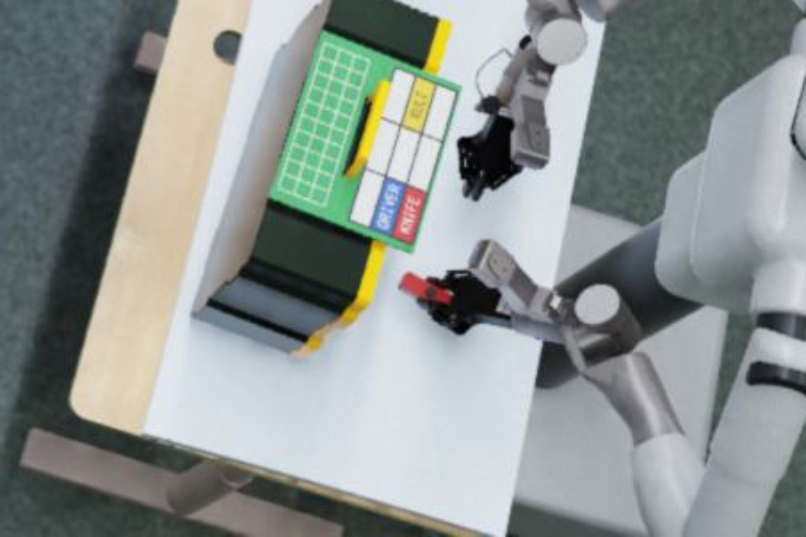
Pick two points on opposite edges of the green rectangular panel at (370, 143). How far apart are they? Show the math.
True size ≈ 19.0 cm
Endpoints: (293, 118), (439, 165)
Size in pixels = √((439 − 293)² + (165 − 118)²) = 153 px
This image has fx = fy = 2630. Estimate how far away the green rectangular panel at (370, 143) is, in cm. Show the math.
Distance from the camera = focal length × true size / size in pixels = 2630 × 19.0 / 153 = 326.6 cm
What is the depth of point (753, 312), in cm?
303.7
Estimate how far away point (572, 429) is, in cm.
390.9
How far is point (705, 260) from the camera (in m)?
3.139
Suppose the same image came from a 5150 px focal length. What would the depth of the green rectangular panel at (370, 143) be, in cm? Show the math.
Distance from the camera = focal length × true size / size in pixels = 5150 × 19.0 / 153 = 639.5 cm
